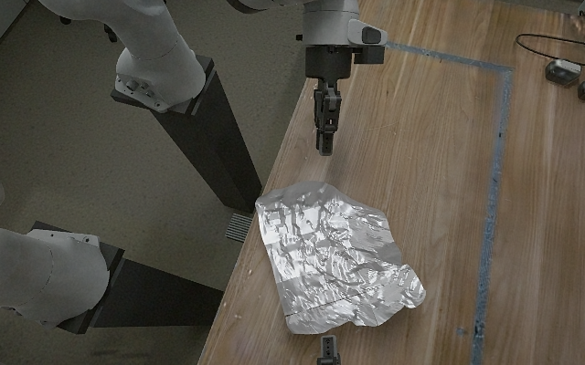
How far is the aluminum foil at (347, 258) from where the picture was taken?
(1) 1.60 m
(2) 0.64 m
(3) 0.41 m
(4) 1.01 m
2
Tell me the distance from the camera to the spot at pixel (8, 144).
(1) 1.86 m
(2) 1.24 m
1
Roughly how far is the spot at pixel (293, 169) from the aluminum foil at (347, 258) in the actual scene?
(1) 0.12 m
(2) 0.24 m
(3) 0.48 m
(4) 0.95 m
2
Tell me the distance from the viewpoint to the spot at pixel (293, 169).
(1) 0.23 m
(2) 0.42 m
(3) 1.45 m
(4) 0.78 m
4
